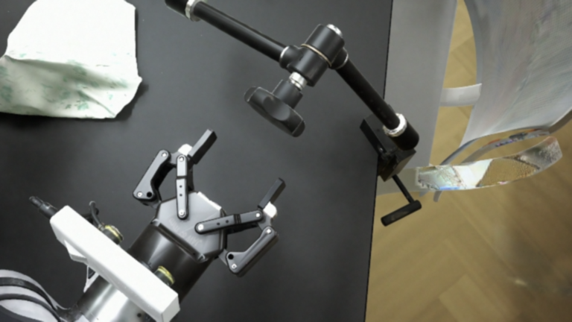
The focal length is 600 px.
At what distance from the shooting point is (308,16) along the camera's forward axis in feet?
2.97

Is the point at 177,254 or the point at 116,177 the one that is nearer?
the point at 177,254

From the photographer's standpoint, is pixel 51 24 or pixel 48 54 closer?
pixel 48 54

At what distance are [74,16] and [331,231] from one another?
468 millimetres

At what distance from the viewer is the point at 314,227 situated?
0.81 meters

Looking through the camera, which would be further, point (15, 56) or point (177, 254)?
point (15, 56)

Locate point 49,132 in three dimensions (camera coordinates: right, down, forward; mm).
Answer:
(-328, -40, 827)

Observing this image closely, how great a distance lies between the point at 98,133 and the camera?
831 millimetres

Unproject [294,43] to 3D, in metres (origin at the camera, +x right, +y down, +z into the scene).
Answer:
(0.013, -0.175, 0.889)

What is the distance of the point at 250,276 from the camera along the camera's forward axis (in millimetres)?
781

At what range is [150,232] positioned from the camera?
57.7 centimetres

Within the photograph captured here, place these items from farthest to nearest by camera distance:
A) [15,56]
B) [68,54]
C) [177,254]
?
[68,54], [15,56], [177,254]

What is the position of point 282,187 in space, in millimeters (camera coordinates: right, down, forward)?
(-3, 27, 614)

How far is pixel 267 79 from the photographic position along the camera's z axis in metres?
0.87

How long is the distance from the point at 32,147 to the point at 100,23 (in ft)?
0.65

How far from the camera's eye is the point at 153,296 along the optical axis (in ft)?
1.60

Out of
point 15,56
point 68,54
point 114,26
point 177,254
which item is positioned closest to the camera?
point 177,254

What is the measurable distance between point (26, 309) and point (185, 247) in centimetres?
15.9

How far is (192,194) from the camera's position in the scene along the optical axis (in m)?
0.61

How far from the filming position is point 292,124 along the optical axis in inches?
23.70

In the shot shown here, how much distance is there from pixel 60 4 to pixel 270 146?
1.189ft

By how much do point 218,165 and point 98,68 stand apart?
0.682 feet

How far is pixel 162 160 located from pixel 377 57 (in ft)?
1.34
